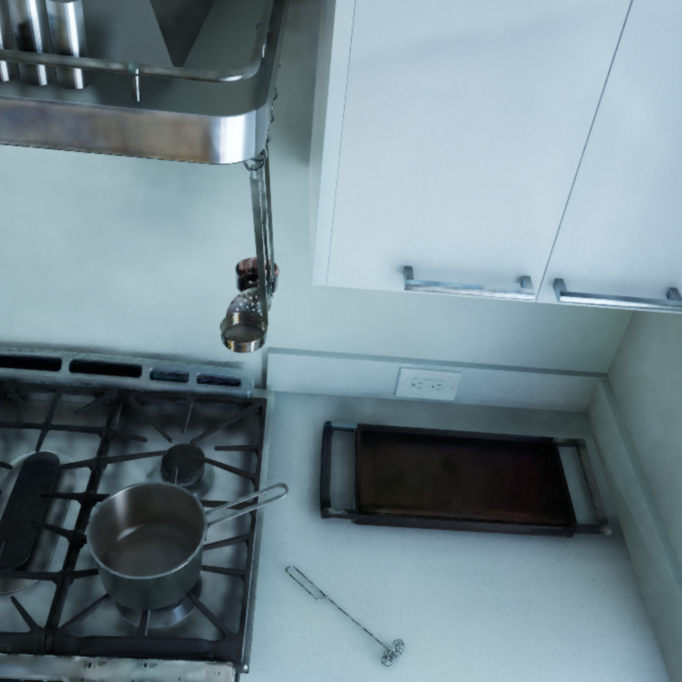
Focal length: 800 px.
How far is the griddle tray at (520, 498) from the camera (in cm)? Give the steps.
Real span ≈ 52.0 cm
Opposite edges: (320, 471), (599, 490)
Apparent span = √((599 - 320)² + (490 - 471)²) = 280 px
Distance = focal length · real span / apparent span = 800 · 52.0 / 280 = 148.6 cm
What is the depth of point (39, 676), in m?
1.109
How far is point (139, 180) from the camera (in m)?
1.325
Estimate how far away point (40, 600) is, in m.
1.256
